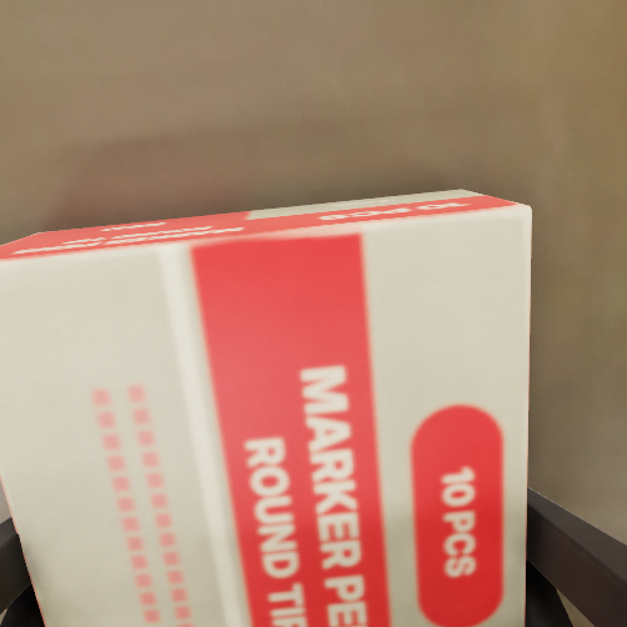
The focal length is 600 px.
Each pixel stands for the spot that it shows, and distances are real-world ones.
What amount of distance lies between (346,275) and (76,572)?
0.205ft

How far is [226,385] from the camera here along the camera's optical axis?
0.084 m

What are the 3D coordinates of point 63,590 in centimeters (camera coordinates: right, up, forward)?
(-3.9, -4.4, 9.2)

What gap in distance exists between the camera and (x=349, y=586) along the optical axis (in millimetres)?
94

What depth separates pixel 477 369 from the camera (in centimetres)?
8.5

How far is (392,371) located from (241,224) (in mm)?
32

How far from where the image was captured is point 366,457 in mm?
88

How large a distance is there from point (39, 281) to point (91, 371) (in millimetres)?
14

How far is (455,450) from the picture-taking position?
8.8 centimetres

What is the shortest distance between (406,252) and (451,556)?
50 millimetres

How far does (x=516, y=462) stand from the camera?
8.9cm

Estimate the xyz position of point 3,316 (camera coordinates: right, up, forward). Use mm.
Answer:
(-42, -1, 81)

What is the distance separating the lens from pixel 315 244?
3.14 inches

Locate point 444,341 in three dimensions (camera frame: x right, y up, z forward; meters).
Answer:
(0.018, -0.004, 0.084)

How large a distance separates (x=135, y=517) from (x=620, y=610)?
0.068 meters

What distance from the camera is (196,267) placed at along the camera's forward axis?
0.080 m

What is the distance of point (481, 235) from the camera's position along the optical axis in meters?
0.080

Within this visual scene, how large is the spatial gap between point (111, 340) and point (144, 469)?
0.066 ft
